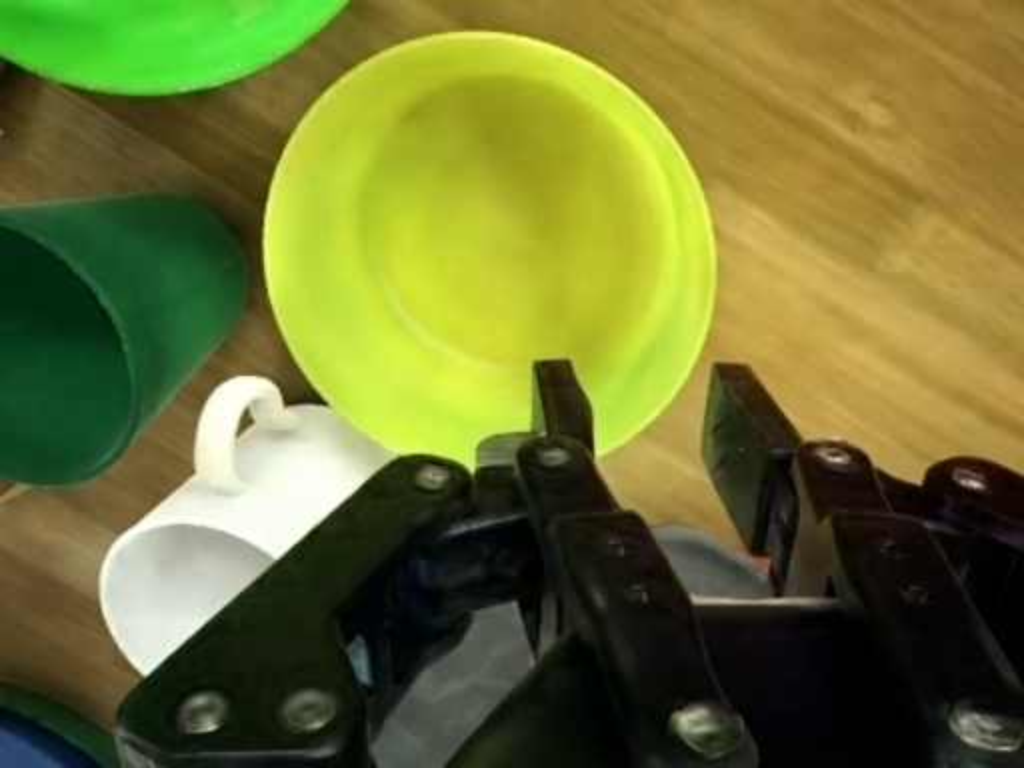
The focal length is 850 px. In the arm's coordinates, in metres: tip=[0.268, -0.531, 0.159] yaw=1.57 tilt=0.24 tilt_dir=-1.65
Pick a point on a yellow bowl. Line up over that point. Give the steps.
Yellow bowl: pixel (487, 151)
Going straight down, the gripper lands at: (657, 278)
Gap right in the picture: about -0.054 m
Gap up in the picture: about 0.034 m
Picture right, in the arm's axes = (cos(yaw), sin(yaw)) = (cos(1.57), sin(1.57)) = (0.001, 1.000)
Picture up, in the arm's axes = (-sin(yaw), cos(yaw)) = (-1.000, 0.001)
Move = gap right * picture right + gap up * picture up = -0.054 * (0.001, 1.000) + 0.034 * (-1.000, 0.001) = (-0.034, -0.054) m
New position = tip + move = (0.268, -0.531) + (-0.034, -0.054) = (0.234, -0.585) m
Length of the move = sqrt((-0.034)^2 + (-0.054)^2) = 0.064 m
Lined up before the move (within 0.02 m)? 0.064 >= 0.02, so no
